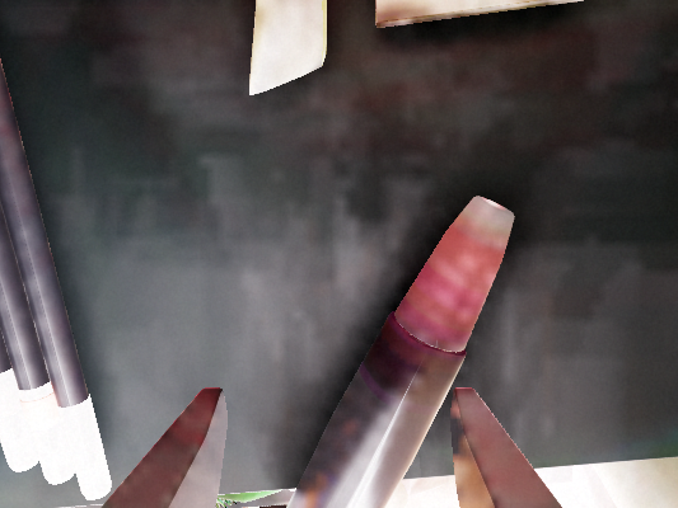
Work out how far the cream flared strip near <304, 29> is from the camera's viewpoint.

133 millimeters

distance camera point <366, 419>

148 millimeters

Estimate the camera's range to the red-tipped tube near <397, 371>.

144 millimeters

